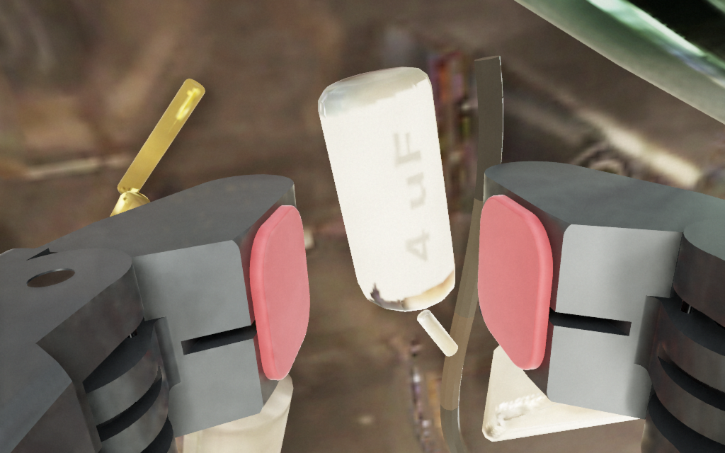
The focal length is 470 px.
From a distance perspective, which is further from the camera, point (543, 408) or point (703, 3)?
point (543, 408)

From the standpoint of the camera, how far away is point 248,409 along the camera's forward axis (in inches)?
3.70

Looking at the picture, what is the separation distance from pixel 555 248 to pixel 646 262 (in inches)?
0.56

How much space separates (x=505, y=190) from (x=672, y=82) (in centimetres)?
4.1

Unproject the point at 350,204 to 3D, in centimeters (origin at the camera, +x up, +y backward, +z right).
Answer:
(0.5, -11.9, -0.3)

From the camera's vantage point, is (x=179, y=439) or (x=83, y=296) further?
(x=179, y=439)

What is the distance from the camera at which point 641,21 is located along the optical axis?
0.084 meters

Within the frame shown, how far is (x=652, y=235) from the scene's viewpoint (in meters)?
0.077

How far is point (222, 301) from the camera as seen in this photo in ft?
0.278

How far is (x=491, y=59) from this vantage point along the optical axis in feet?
0.397

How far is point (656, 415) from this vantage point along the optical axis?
3.15 inches

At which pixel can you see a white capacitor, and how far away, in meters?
[394, 244], 0.118 meters

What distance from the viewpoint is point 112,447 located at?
0.068 m

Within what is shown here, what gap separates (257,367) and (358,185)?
4.7 centimetres

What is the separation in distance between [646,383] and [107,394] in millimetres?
90

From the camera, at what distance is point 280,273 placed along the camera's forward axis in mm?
97

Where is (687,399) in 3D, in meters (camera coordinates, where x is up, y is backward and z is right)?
(-0.026, -0.071, 0.049)

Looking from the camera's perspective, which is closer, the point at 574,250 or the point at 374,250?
the point at 574,250
